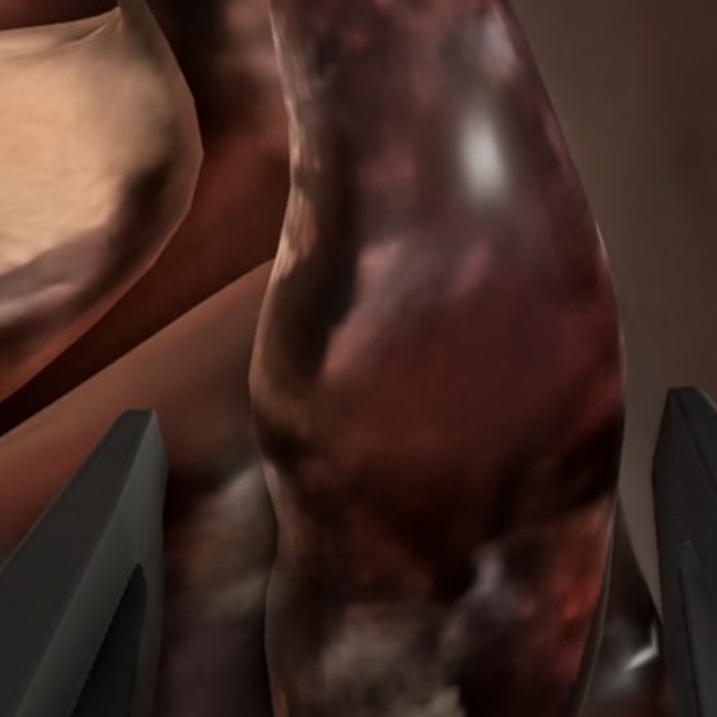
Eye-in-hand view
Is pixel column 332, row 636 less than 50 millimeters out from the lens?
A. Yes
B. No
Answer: B. No
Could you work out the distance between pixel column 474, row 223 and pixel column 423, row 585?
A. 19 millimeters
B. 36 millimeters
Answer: B. 36 millimeters
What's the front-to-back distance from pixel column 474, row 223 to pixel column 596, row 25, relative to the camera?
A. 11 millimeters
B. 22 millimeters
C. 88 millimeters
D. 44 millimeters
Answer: D. 44 millimeters
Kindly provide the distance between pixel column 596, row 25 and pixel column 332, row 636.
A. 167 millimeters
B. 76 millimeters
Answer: B. 76 millimeters
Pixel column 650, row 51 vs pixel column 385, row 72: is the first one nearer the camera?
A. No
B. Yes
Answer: A. No
